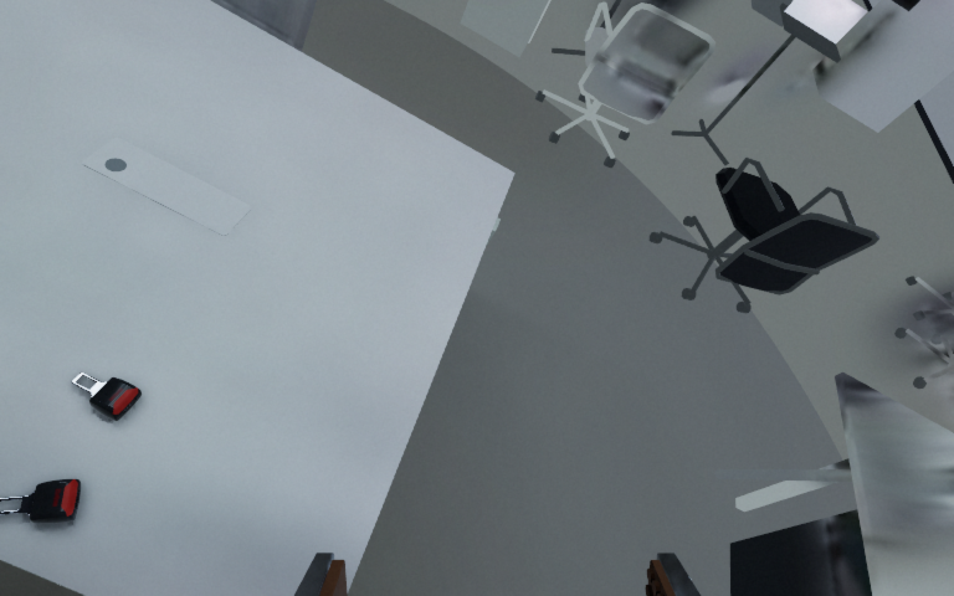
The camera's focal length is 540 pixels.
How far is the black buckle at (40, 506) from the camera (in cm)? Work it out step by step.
Physical size ≈ 5.0 cm
Endpoints: (40, 483), (40, 523)
Apparent size = 523 - 483 = 40 px
Distance from the camera = focal length · physical size / apparent size = 540 · 5.0 / 40 = 67.5 cm
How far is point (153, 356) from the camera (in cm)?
86.6
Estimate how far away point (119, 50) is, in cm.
119.1
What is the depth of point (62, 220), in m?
0.933
